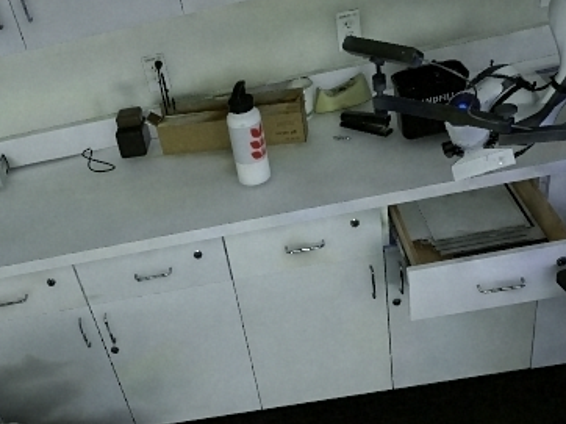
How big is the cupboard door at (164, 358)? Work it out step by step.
Real size: about 42.7 cm
Edge pixels: (114, 368), (246, 344)
Apparent size = sqrt((246 - 114)^2 + (368 - 344)^2) = 134 px
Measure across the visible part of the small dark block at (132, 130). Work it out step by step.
Real size: about 15.1 cm
Edge pixels: (129, 108), (136, 156)
Apparent size = sqrt((136 - 129)^2 + (156 - 108)^2) = 49 px
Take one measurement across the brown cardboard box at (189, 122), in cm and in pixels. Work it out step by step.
Real size: about 15.7 cm
Edge pixels: (187, 100), (192, 152)
Apparent size = sqrt((192 - 187)^2 + (152 - 100)^2) = 52 px
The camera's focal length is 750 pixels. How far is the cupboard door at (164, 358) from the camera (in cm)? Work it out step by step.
Depth = focal length * real size / apparent size = 750 * 42.7 / 134 = 239.0 cm
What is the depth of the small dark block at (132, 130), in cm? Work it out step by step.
Depth = focal length * real size / apparent size = 750 * 15.1 / 49 = 231.1 cm
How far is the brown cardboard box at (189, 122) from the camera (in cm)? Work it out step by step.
Depth = focal length * real size / apparent size = 750 * 15.7 / 52 = 226.4 cm
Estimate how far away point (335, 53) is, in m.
2.34
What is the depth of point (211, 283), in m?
2.15
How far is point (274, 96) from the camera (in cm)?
223.1
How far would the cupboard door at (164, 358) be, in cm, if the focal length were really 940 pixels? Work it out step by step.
Depth = focal length * real size / apparent size = 940 * 42.7 / 134 = 299.5 cm
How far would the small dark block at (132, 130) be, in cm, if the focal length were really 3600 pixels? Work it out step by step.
Depth = focal length * real size / apparent size = 3600 * 15.1 / 49 = 1109.4 cm
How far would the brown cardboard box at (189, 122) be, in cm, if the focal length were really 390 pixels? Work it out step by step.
Depth = focal length * real size / apparent size = 390 * 15.7 / 52 = 117.8 cm
